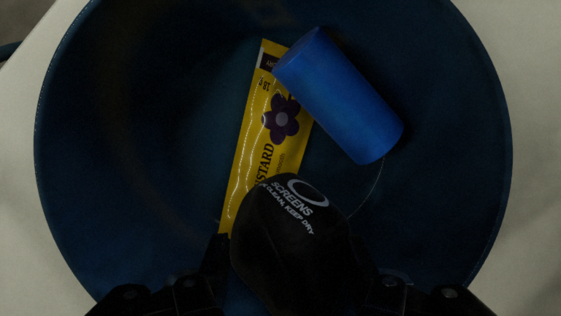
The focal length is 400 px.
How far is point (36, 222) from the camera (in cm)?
22.4
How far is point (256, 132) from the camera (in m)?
0.20
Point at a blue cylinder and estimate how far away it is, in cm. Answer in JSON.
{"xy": [325, 101], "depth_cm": 16.9}
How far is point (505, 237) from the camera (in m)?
0.23
